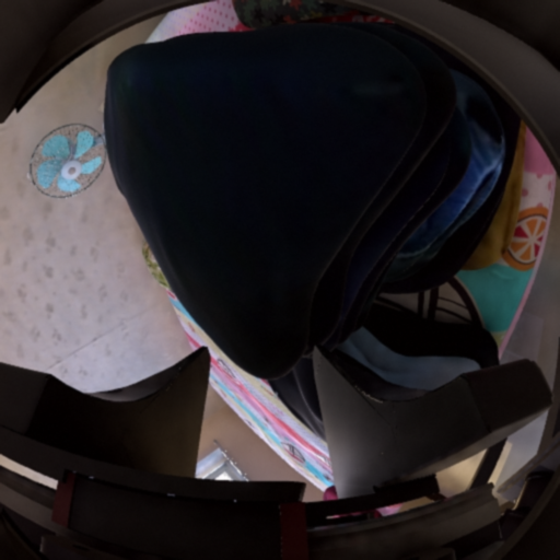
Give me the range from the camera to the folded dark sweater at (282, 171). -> Approximately 9.3 cm.
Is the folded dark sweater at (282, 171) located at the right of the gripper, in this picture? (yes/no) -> Yes.
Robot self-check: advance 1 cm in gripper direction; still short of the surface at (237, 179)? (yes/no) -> Yes.
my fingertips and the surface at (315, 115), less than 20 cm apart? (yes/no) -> Yes.
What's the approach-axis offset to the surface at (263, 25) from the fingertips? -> Approximately 29.8 cm.
